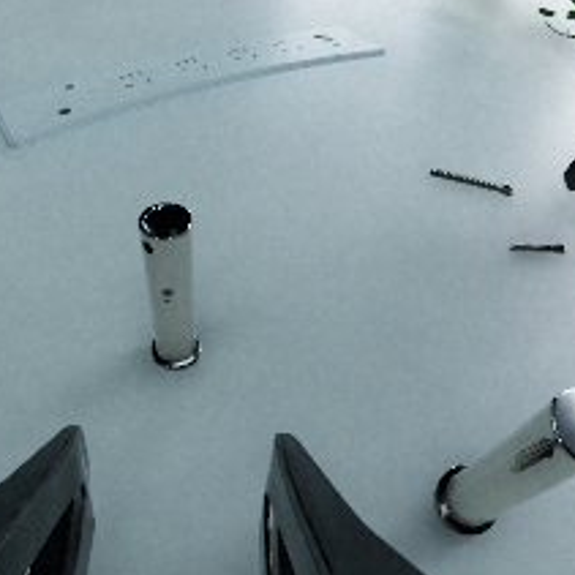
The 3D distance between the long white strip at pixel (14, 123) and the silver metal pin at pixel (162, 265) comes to 19.8 cm.
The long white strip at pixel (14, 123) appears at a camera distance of 24.6 cm.
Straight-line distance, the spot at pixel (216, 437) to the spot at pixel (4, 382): 8.0 cm.
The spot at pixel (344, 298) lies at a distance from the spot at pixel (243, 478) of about 8.5 cm.
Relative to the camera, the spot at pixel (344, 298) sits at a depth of 19.7 cm.
